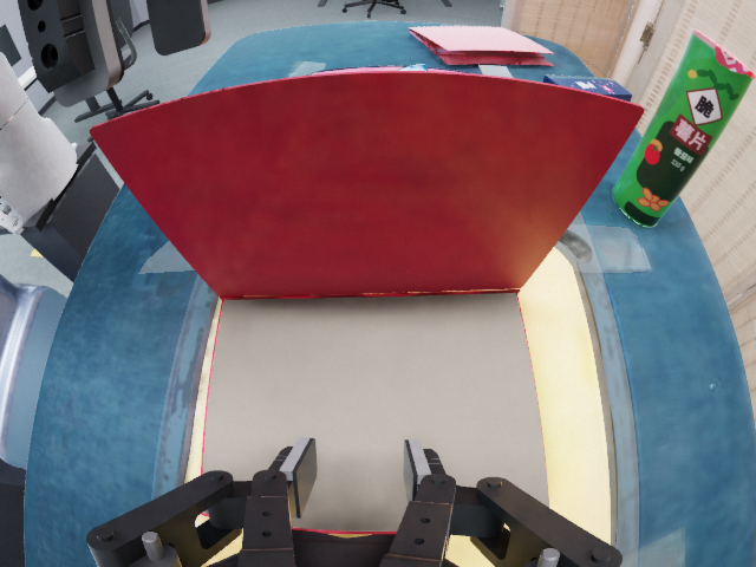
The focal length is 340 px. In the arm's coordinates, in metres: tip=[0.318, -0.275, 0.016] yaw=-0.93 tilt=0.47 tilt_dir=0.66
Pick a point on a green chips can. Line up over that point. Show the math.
Green chips can: pixel (691, 137)
Where the gripper would land: (364, 461)
Offset right in the image ≈ 0.275 m
Offset up in the image ≈ 0.198 m
Image right, in the arm's axes = (cos(yaw), sin(yaw)) = (cos(-0.93), sin(-0.93)) = (0.598, -0.802)
Image up, in the arm's axes = (-sin(yaw), cos(yaw)) = (0.802, 0.598)
Move = offset right × image right + offset up × image up = 0.275 × (0.598, -0.802) + 0.198 × (0.802, 0.598) = (0.323, -0.102) m
Target = tip + move = (0.318, -0.275) + (0.323, -0.102) = (0.641, -0.377) m
Length of the move = √(0.323² + (-0.102)²) = 0.339 m
Lined up to begin with (within 0.02 m)? 0.339 ≥ 0.02, so no
